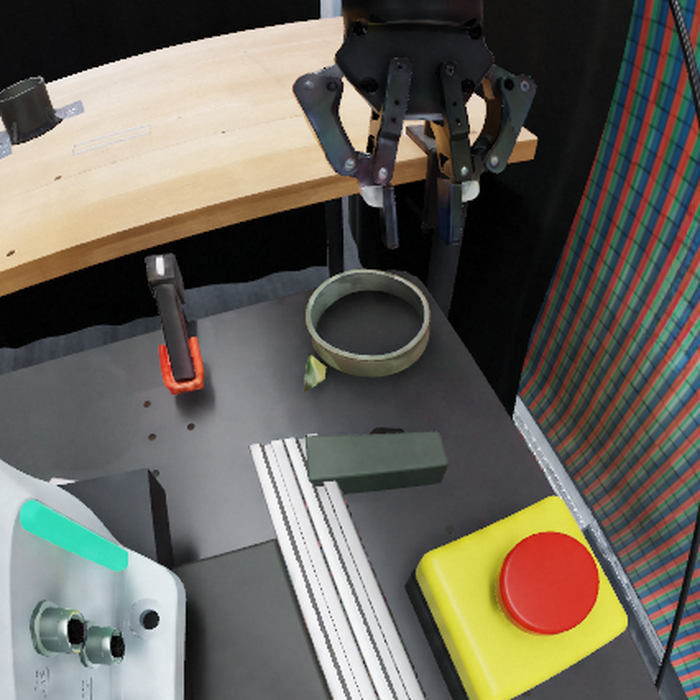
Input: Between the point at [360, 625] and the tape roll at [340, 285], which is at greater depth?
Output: the tape roll at [340, 285]
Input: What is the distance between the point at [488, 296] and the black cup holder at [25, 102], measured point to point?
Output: roughly 0.757 metres
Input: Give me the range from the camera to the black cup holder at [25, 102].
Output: roughly 0.519 metres
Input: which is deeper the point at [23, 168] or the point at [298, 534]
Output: the point at [23, 168]
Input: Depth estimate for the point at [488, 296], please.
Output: roughly 0.791 metres
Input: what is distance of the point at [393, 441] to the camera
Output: roughly 0.265 metres
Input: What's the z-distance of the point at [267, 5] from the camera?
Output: roughly 0.968 metres
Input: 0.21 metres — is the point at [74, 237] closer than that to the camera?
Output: no
